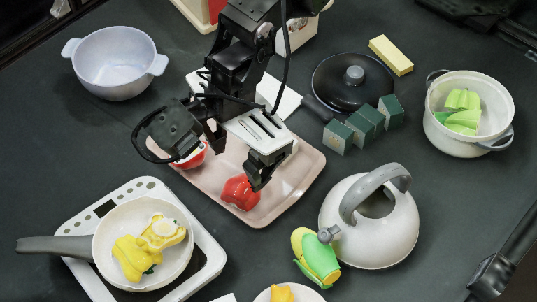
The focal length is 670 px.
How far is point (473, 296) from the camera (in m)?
0.800
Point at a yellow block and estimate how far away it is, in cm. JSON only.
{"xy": [389, 52], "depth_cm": 101.7}
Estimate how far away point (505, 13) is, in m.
1.037
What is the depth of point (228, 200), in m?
0.868
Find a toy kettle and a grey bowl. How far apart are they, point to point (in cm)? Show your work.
Toy kettle: at (357, 233), depth ~ 78.3 cm
Grey bowl: at (103, 63), depth ~ 101.3 cm
Gap across the image ~ 41.9 cm
Depth gap = 101.3 - 78.3 = 23.0 cm
Distance = sqrt(gap across the image**2 + depth gap**2) = sqrt(41.9**2 + 23.0**2) = 47.8 cm
